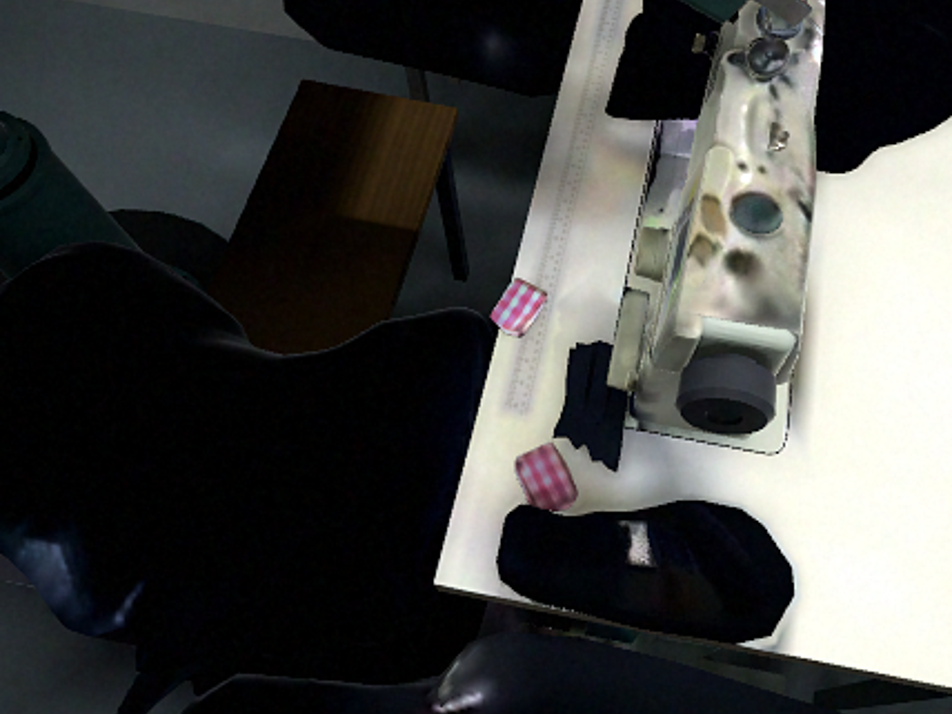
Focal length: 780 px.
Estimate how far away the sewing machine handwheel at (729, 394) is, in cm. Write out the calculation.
Actual size: about 7.1 cm
Endpoints: (676, 394), (776, 394)
Apparent size = 776 - 676 = 100 px
Depth = focal length * actual size / apparent size = 780 * 7.1 / 100 = 55.4 cm
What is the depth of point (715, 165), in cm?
62.1
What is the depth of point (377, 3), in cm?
124.3
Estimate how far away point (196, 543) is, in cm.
76.2
